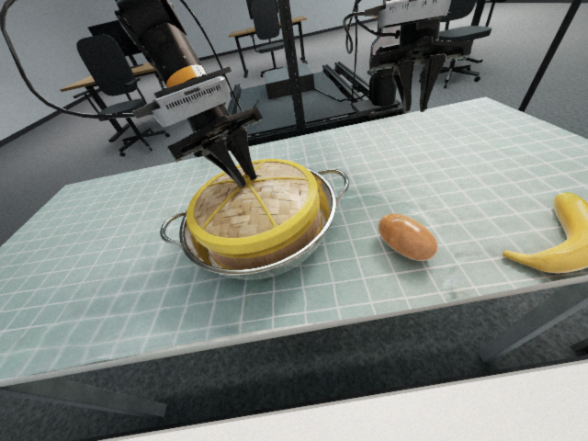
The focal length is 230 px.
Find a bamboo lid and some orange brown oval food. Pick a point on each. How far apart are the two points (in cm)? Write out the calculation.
Bamboo lid: at (250, 215), depth ≈ 32.4 cm
Orange brown oval food: at (401, 240), depth ≈ 33.7 cm
Offset across the image ≈ 22.5 cm
Depth offset = 33.7 - 32.4 = 1.3 cm
Distance = sqrt(offset across the image^2 + depth offset^2) = sqrt(22.5^2 + 1.3^2) = 22.5 cm
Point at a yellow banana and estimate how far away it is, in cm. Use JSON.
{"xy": [567, 251], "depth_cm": 29.3}
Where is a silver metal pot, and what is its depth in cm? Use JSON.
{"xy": [326, 196], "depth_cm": 42.8}
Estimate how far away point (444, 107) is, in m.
0.72
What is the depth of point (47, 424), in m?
0.94
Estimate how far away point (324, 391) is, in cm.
86.3
